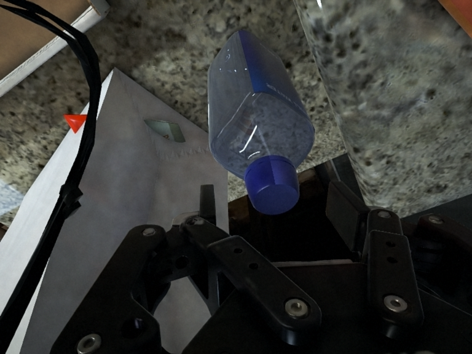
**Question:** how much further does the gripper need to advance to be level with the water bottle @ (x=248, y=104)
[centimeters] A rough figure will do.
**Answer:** 3 centimeters

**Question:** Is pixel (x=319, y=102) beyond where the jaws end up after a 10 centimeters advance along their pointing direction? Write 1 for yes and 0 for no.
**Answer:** 1

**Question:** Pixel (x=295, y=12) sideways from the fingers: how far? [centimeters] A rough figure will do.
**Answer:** right by 5 centimeters

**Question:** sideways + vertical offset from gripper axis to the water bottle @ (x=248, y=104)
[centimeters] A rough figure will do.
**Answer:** left by 1 centimeter and up by 5 centimeters

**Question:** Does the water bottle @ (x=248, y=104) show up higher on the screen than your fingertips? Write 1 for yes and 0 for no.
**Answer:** 1

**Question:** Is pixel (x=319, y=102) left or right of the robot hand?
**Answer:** right

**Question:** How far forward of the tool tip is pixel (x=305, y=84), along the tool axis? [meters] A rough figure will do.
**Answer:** 0.17 meters

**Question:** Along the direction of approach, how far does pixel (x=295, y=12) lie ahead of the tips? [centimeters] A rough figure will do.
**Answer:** 15 centimeters

